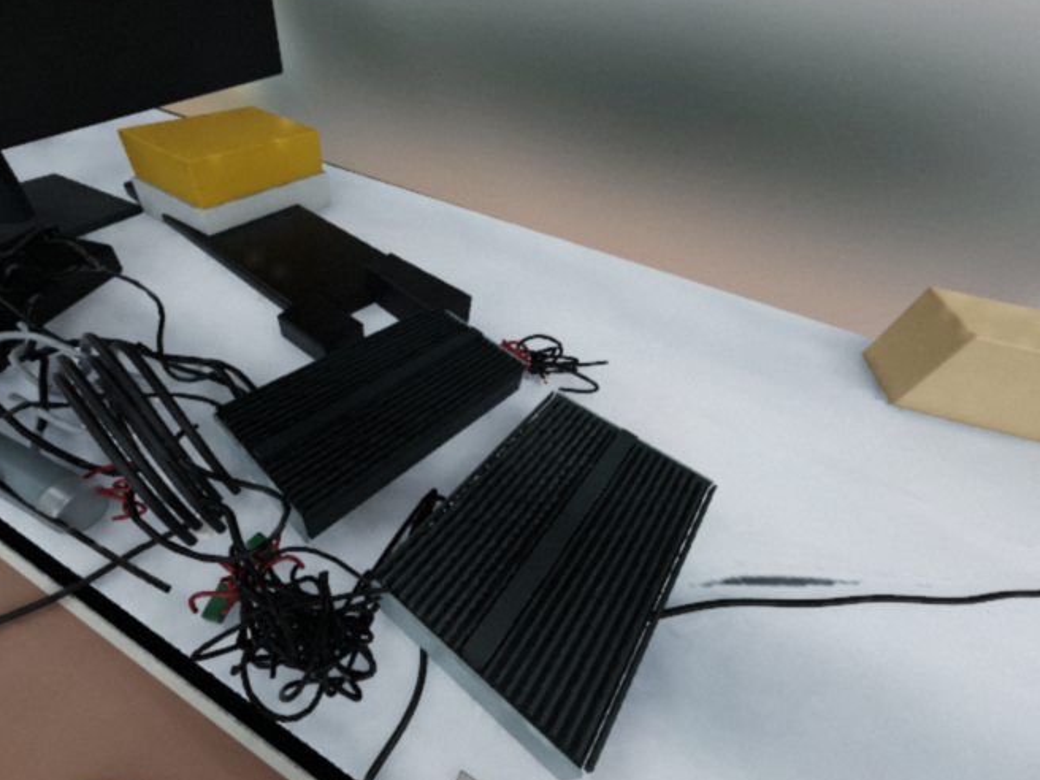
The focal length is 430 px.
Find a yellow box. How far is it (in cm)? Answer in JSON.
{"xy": [278, 152], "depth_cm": 57.9}
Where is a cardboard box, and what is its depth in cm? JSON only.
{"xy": [953, 363], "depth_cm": 44.1}
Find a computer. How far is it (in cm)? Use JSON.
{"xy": [535, 565], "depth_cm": 27.2}
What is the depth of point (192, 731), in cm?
23.6
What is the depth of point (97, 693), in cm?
24.3
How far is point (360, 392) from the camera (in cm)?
35.7
